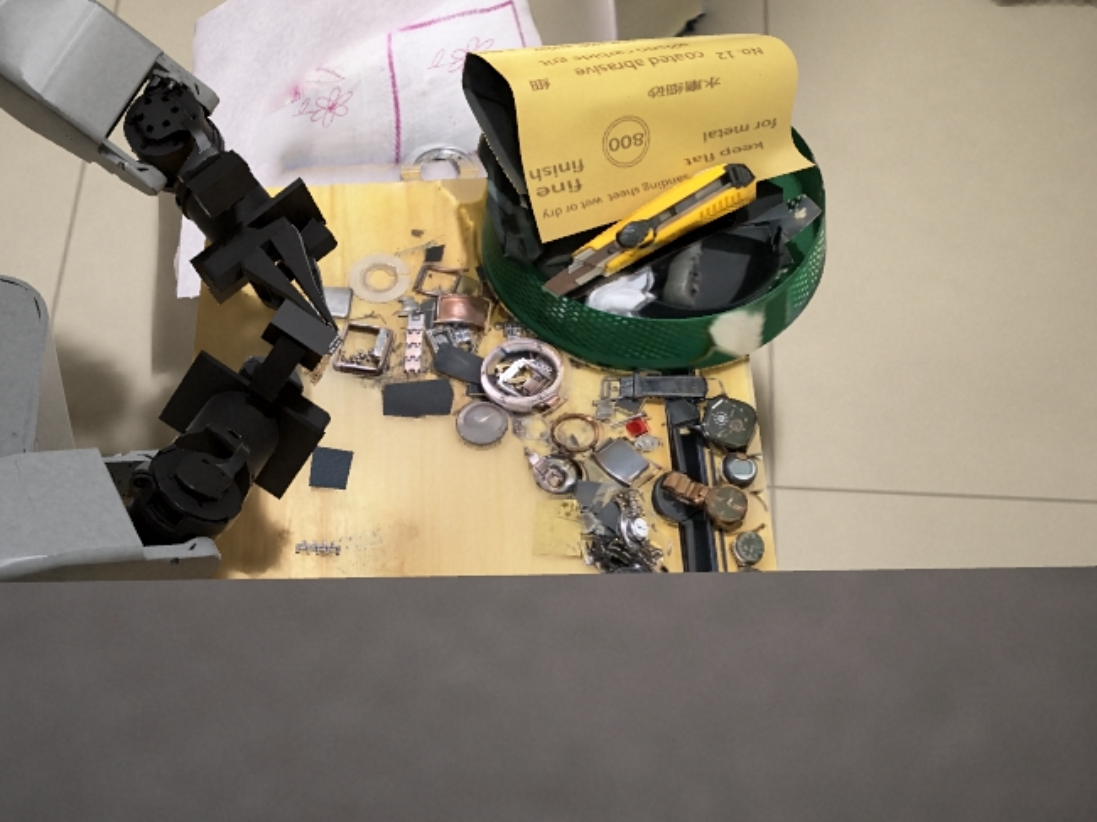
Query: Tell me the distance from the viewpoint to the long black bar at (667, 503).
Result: roughly 196 centimeters
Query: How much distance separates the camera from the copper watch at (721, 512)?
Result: roughly 195 centimeters
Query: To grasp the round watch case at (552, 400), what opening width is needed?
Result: roughly 6 centimeters
